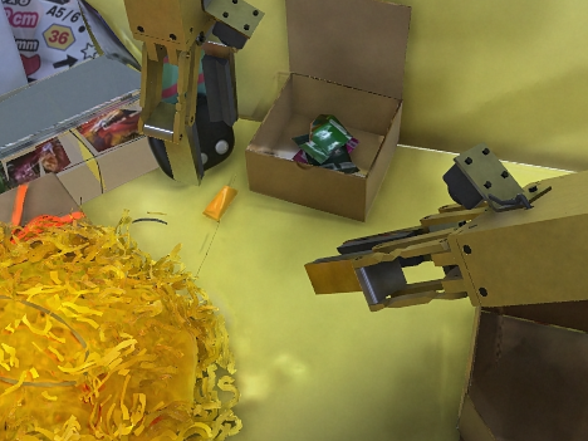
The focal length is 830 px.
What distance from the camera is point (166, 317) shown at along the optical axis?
60.4 centimetres

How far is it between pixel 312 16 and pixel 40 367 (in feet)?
1.185

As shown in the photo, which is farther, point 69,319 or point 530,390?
point 530,390

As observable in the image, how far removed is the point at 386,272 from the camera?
473 mm

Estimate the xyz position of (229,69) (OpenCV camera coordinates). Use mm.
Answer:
(-51, -119, 655)

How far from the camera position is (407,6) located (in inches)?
26.16

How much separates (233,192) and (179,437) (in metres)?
0.234

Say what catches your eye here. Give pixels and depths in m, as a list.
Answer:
- open brown box [321, 32]: 0.718 m

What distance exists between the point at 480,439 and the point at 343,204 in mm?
240

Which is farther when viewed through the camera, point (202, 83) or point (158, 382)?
point (202, 83)

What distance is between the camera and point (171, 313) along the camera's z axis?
23.40 inches

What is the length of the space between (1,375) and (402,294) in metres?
0.270

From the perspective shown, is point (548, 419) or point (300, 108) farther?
point (300, 108)

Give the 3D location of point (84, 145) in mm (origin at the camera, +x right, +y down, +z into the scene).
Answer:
(-181, -65, 727)

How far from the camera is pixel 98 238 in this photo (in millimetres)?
603

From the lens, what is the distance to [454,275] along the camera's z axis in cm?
43.1

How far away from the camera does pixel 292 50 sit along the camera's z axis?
0.749 metres

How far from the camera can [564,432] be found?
1.939 ft
